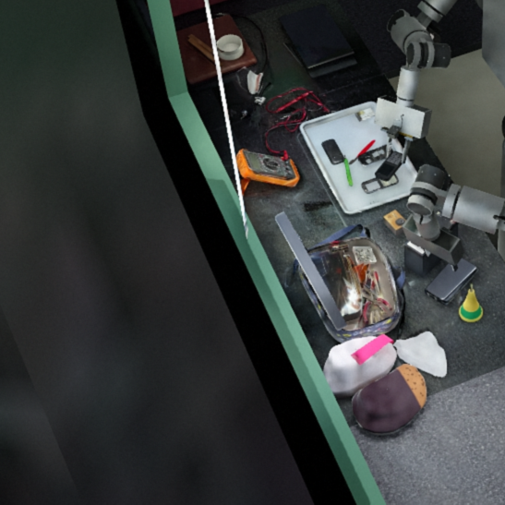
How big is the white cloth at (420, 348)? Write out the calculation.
Real size ≈ 12.3 cm
Endpoints: (401, 339), (445, 360)
Size in pixels = sqrt((445 - 401)^2 + (360 - 339)^2) = 49 px
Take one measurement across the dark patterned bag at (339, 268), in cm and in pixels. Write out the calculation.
Real size ≈ 22.7 cm
Endpoints: (305, 289), (378, 245)
Size in pixels = sqrt((378 - 305)^2 + (289 - 245)^2) = 85 px
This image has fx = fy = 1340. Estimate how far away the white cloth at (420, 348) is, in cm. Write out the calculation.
Distance from the camera = focal length * real size / size in pixels = 1340 * 12.3 / 49 = 336.4 cm
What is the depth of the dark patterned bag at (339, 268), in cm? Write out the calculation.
Distance from the camera = focal length * real size / size in pixels = 1340 * 22.7 / 85 = 357.9 cm
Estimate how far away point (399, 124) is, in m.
3.577
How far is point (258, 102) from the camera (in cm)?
398.0
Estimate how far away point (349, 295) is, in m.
3.404
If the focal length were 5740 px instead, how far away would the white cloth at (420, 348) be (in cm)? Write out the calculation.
Distance from the camera = focal length * real size / size in pixels = 5740 * 12.3 / 49 = 1440.9 cm
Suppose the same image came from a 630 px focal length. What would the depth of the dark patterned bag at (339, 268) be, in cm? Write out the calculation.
Distance from the camera = focal length * real size / size in pixels = 630 * 22.7 / 85 = 168.2 cm
